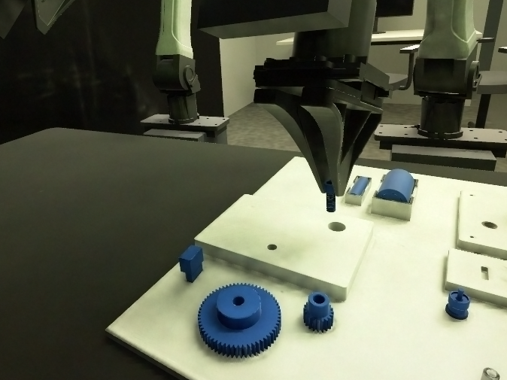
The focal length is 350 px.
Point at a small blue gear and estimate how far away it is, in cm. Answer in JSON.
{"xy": [318, 311], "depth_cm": 25.2}
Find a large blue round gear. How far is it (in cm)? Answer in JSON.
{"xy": [238, 326], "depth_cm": 24.9}
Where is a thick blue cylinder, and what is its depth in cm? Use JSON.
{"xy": [402, 180], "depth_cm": 39.5}
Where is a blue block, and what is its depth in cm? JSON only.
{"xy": [189, 257], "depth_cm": 30.6}
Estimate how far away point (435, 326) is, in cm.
25.3
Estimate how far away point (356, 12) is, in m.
0.242
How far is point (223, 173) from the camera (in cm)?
54.4
